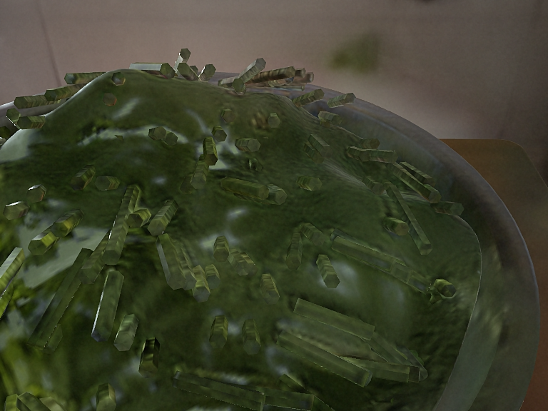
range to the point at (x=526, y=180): 13.9 inches
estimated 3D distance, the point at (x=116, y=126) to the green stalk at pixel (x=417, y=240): 4.0 inches
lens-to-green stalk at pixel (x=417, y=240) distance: 6.6 inches
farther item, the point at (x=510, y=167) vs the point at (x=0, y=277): the point at (x=510, y=167)
